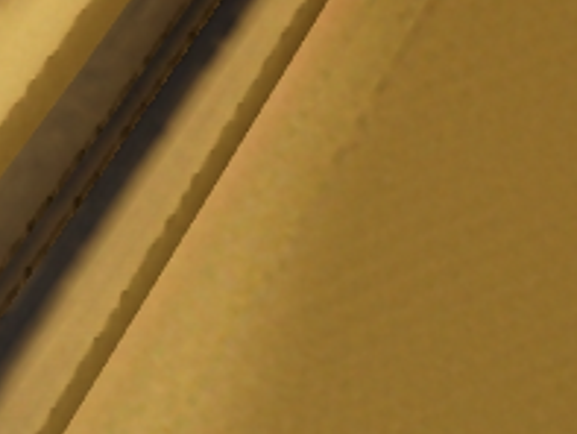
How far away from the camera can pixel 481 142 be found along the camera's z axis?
0.587 meters

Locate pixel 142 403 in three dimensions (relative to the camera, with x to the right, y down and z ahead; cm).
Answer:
(-1.7, 2.1, 56.6)

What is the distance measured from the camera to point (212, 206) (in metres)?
0.578

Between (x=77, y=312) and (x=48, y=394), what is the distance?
0.011m

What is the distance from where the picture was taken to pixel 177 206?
58.8 centimetres

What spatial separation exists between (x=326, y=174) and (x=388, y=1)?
2.5 cm

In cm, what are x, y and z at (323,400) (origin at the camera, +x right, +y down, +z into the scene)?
(0.4, 2.1, 56.9)

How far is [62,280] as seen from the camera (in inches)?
22.90

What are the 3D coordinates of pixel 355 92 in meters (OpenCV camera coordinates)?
(0.008, -0.015, 0.587)

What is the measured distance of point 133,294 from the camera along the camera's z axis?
0.582m

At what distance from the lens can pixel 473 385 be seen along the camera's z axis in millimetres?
573

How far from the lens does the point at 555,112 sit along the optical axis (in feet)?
1.936

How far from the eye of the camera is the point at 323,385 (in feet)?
1.871

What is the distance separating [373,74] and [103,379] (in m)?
0.052

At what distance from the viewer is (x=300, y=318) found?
1.881ft
